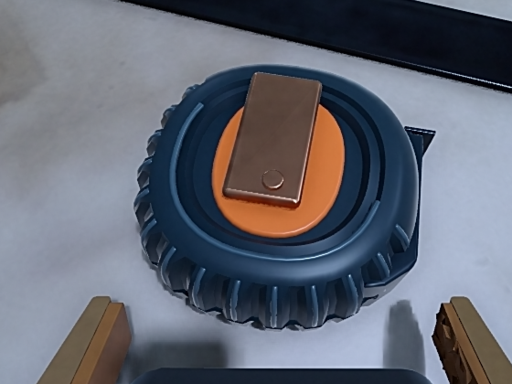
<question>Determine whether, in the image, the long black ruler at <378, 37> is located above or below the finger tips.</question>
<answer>Above</answer>
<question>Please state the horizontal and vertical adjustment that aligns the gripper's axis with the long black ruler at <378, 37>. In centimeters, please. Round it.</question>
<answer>Right by 4 centimeters, up by 5 centimeters</answer>
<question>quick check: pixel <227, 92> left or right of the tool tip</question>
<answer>Left</answer>
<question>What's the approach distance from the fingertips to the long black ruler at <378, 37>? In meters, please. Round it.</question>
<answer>0.10 meters</answer>
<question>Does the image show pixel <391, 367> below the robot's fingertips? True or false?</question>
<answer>True</answer>
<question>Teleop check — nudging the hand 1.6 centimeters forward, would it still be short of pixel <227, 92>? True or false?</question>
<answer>True</answer>
